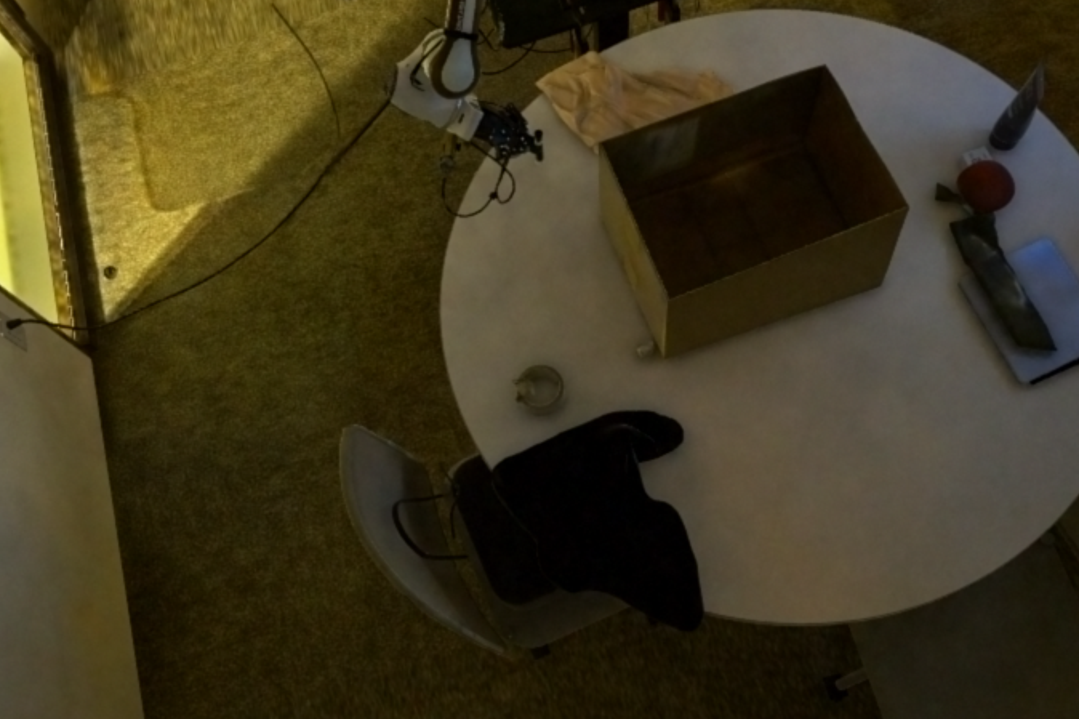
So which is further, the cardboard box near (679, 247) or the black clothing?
the cardboard box
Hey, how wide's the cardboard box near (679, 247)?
1.7 feet
